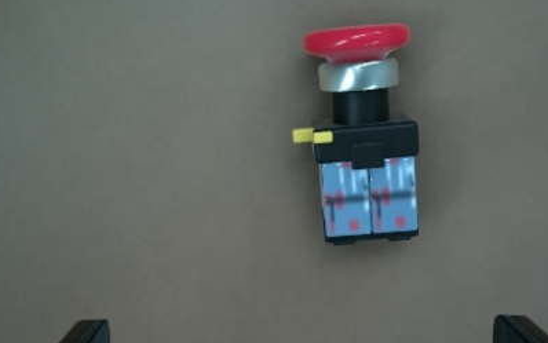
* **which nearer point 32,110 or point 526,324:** Point 526,324.
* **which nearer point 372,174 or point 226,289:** Point 372,174.
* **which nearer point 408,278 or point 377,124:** Point 377,124.
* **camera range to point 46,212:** 0.293 m.
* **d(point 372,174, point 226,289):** 0.085 m.
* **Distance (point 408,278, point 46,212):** 0.156 m.
